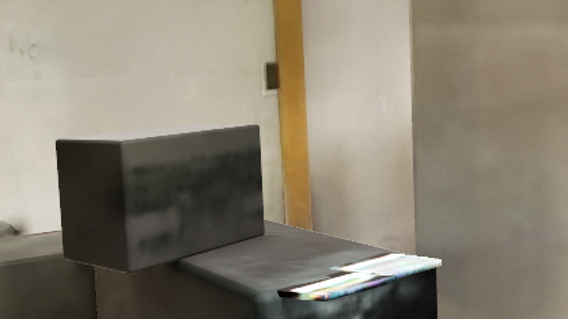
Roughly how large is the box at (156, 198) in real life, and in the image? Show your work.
Actual size ≈ 21.5 cm
Edges: (60, 209), (261, 187)
Size in the image = sqrt((261 - 60)^2 + (209 - 187)^2) = 202 px
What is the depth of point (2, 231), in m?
1.24
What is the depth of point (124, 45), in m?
1.26
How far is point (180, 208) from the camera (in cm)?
72.2
